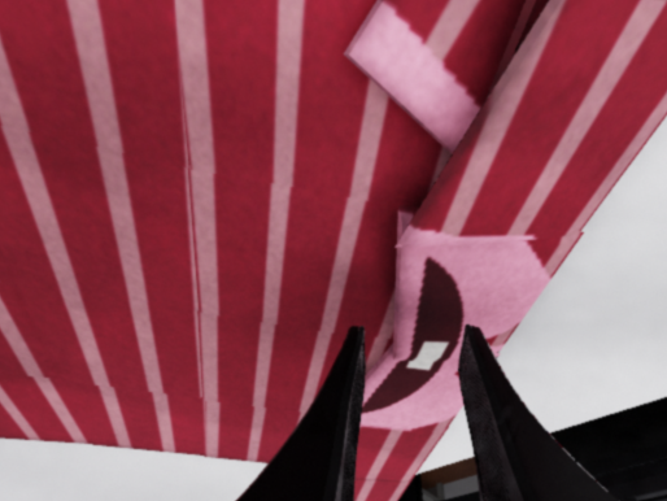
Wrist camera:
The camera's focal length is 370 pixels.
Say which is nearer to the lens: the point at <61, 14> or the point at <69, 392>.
Of the point at <61, 14> and the point at <69, 392>, nearest the camera position is the point at <61, 14>.

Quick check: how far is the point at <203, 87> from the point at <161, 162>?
A string stretched from the point at <203, 87> to the point at <161, 162> would measure 31 millimeters.

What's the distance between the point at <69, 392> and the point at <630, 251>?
The point at <69, 392> and the point at <630, 251> are 286 millimeters apart.

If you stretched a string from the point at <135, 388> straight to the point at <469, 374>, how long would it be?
The actual distance between the point at <135, 388> and the point at <469, 374> is close to 181 millimeters.

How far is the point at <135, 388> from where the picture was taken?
The distance from the camera to the point at <135, 388> is 216 millimeters.

